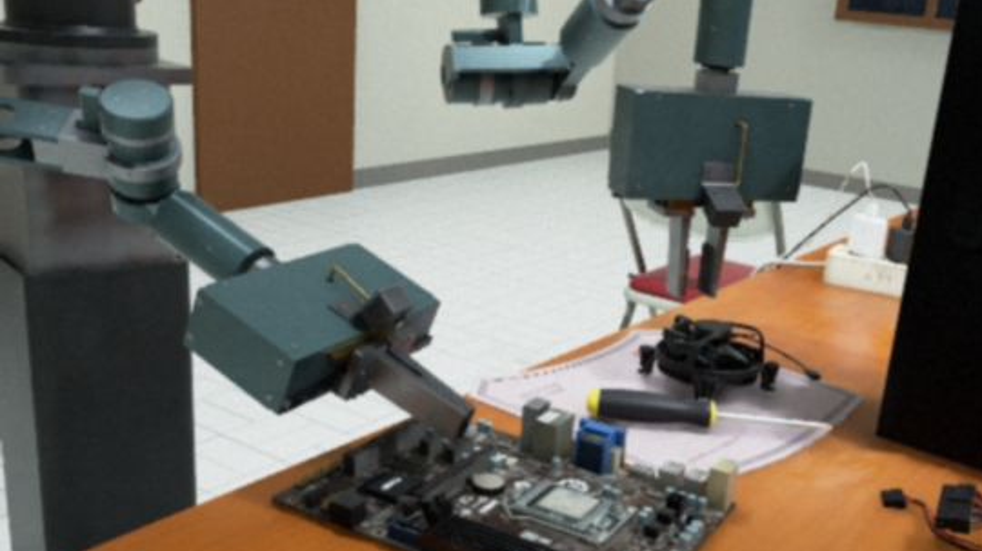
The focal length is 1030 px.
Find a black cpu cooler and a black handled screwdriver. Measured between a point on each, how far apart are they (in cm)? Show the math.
Black cpu cooler: at (706, 348), depth ≈ 84.5 cm
Black handled screwdriver: at (659, 410), depth ≈ 78.0 cm
Gap across the image ≈ 6.2 cm
Depth gap = 84.5 - 78.0 = 6.5 cm
Straight-line distance = √(gap across the image² + depth gap²) = √(6.2² + 6.5²) = 9.0 cm
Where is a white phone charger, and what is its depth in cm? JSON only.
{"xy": [870, 237], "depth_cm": 122.0}
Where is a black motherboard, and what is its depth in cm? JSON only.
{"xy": [584, 475], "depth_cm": 69.7}
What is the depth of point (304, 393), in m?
0.634
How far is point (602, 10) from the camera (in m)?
0.892
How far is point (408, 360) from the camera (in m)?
0.674
